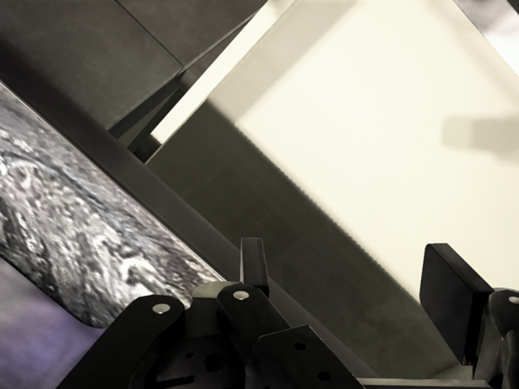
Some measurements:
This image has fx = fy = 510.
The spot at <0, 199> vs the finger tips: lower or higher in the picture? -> In the picture, the spot at <0, 199> appears higher than the finger tips.
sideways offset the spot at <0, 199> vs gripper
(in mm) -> Lining my fingers up with the spot at <0, 199> takes a sideways move of 208 millimetres left.
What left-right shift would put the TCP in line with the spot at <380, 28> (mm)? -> The left/right gap between the gripper fingers and the spot at <380, 28> measures 80 millimetres right.
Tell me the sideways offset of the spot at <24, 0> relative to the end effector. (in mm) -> The left/right gap between the gripper fingers and the spot at <24, 0> measures 202 millimetres left.
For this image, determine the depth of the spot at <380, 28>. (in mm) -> The camera sees the spot at <380, 28> at a depth of 421 millimetres.
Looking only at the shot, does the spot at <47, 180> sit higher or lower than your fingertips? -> The spot at <47, 180> is higher in the shot.
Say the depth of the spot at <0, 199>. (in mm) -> From the viewpoint of this photo, the spot at <0, 199> is 363 millimetres away.
